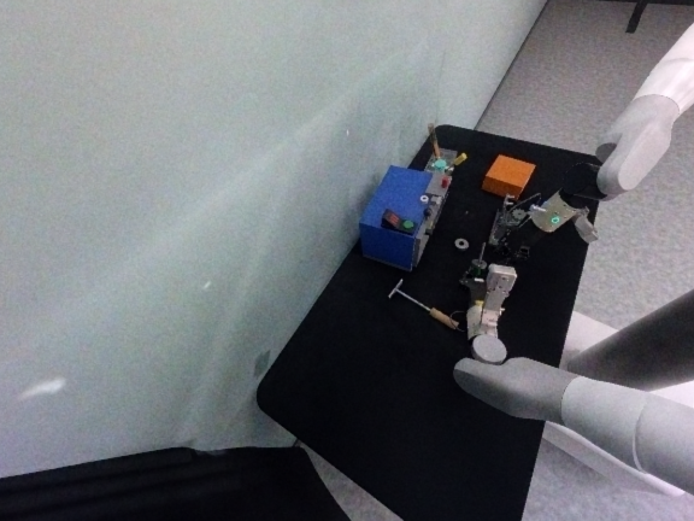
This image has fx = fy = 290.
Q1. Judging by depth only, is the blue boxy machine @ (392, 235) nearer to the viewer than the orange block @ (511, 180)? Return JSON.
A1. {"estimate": true}

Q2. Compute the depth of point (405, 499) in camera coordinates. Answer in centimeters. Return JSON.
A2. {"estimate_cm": 57.7}

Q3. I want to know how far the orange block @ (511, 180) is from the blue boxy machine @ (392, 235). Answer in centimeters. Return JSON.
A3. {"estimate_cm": 47.0}

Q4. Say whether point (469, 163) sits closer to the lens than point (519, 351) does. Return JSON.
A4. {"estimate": false}

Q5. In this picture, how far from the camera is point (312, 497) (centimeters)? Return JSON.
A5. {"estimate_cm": 98.9}

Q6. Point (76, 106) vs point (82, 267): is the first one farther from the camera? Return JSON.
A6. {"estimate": false}

